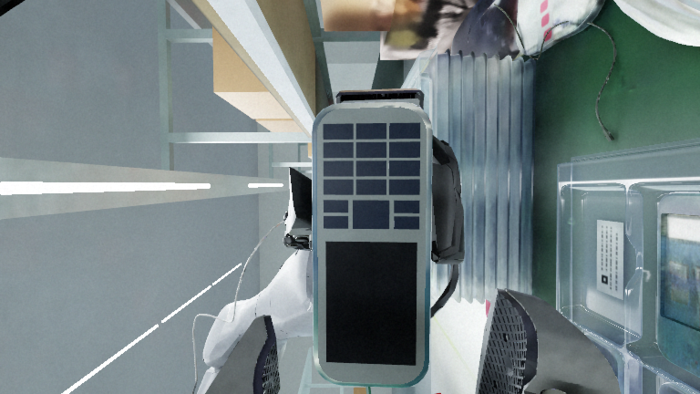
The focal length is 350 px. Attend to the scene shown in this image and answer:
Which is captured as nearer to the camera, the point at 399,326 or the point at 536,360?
the point at 536,360

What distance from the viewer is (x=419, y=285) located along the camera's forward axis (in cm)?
15.1

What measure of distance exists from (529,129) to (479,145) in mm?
72

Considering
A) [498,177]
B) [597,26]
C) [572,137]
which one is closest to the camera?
[597,26]

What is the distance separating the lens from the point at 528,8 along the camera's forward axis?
0.459 meters

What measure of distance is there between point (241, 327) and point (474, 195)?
38.7 cm

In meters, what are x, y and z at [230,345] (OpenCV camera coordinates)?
(-0.179, 0.221, 0.516)

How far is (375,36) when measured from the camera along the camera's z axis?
146.1cm

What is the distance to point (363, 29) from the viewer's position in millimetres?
673

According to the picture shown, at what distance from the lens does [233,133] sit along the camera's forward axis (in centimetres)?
147.4

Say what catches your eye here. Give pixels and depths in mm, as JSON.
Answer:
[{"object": "white label", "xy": [612, 253], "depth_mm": 330}]

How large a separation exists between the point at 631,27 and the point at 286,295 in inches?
17.45

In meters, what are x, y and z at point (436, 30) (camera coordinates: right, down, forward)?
(0.178, -0.344, 0.716)

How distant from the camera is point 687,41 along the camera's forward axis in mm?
219

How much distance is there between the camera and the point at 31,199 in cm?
79.6

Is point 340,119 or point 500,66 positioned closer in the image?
point 340,119

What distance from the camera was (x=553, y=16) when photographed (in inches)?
15.90

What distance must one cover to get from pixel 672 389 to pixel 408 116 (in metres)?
0.300
